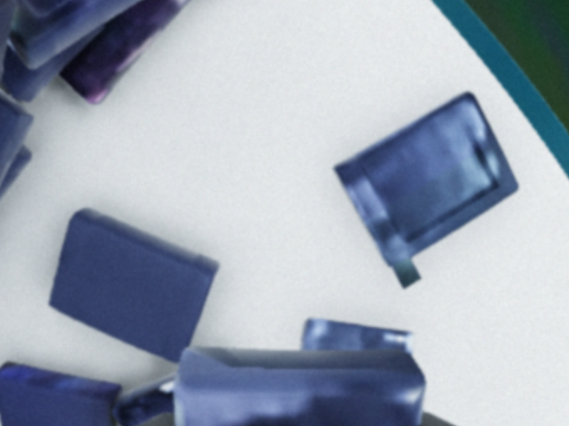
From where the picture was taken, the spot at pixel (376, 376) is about 6 centimeters away.
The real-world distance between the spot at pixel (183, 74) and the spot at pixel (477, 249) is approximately 11 centimeters.
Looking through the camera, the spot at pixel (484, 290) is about 15 centimeters away.
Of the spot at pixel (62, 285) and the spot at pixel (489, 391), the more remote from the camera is the spot at pixel (489, 391).
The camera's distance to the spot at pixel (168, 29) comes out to 14 centimeters.
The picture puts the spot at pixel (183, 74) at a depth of 14 centimeters.
